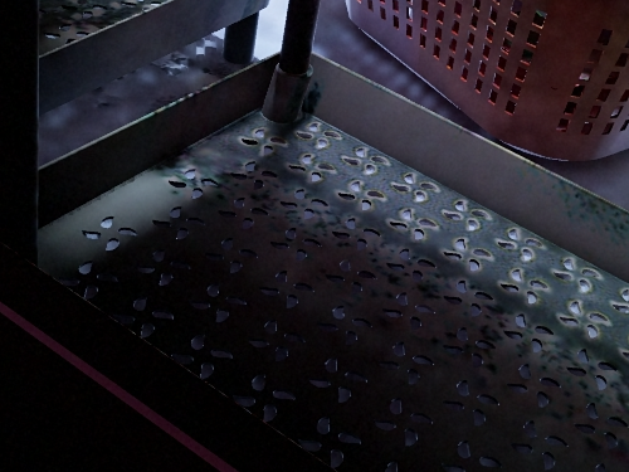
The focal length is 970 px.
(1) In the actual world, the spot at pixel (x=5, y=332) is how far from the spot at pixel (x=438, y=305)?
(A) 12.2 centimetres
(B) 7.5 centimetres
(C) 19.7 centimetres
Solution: (C) 19.7 centimetres
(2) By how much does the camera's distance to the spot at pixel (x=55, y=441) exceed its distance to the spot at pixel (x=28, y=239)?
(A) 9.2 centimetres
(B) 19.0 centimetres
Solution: (A) 9.2 centimetres
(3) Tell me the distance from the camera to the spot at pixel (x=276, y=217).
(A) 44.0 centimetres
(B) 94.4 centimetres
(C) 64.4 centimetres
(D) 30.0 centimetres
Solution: (A) 44.0 centimetres
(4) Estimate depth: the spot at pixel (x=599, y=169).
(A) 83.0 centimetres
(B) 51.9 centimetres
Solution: (B) 51.9 centimetres
